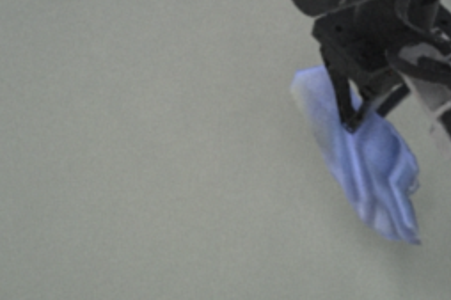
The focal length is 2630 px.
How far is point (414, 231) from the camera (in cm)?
197.4
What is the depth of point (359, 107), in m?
1.940
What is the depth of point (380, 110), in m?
1.988
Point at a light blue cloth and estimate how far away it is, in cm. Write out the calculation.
Position in the image: (379, 157)
Edges: (307, 67), (420, 237)
Span in the image = √((420 - 307)² + (237 - 67)²) = 204 px
Actual span ≈ 15.6 cm
Distance from the camera = focal length × actual span / span in the image = 2630 × 15.6 / 204 = 201.1 cm
